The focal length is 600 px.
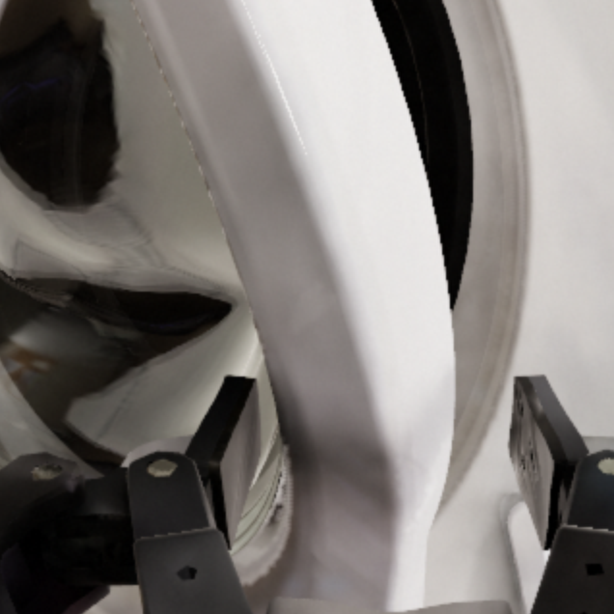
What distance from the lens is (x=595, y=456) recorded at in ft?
0.301

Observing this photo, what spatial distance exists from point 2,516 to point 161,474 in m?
0.026

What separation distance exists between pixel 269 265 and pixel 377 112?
3.3cm

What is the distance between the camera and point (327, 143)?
88 millimetres

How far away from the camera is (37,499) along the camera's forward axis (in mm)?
85

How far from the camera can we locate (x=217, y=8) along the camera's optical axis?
7.6 cm

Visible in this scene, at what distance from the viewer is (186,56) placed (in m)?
0.085

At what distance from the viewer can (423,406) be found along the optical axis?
0.413 ft

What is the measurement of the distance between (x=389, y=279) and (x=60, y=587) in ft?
0.267

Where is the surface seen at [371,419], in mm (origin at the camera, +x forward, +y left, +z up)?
(110, -11, -21)

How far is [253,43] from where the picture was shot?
0.252 ft

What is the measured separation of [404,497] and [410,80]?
0.682m

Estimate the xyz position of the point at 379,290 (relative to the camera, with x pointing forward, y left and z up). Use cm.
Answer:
(10.2, -1.2, 0.3)

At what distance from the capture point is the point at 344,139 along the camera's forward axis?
0.092 meters

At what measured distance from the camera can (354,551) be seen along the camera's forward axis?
144 millimetres

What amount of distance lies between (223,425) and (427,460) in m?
0.049

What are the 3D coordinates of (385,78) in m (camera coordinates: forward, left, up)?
(0.105, -0.014, 0.042)
